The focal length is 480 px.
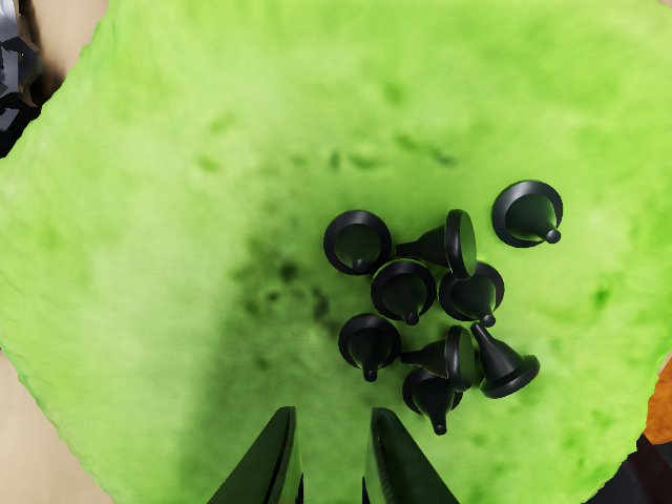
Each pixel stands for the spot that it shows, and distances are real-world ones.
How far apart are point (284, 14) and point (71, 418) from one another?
0.392 ft

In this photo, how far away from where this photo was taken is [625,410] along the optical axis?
0.130 m

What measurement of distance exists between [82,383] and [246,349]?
1.84 inches

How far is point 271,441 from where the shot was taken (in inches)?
3.09

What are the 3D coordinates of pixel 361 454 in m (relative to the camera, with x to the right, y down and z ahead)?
(0.007, 0.057, 0.137)

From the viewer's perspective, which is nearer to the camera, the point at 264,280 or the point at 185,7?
the point at 185,7

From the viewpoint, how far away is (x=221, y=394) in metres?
0.131

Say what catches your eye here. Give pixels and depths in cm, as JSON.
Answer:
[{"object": "black flanged cone", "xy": [524, 217], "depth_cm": 10.2}, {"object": "black funnel-shaped cone", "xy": [377, 344], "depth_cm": 11.4}]

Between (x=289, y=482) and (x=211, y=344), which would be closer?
(x=289, y=482)

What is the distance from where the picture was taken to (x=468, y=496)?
142mm

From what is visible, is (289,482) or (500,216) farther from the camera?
(500,216)

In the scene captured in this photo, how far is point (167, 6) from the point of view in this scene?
0.096 meters

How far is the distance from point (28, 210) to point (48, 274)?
0.054 feet

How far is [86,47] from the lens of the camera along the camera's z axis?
108mm

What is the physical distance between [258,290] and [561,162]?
0.076 metres

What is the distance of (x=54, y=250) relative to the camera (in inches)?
4.60

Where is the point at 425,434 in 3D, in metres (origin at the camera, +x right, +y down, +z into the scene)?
(0.025, 0.050, 0.134)

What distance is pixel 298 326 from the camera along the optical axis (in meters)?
0.123
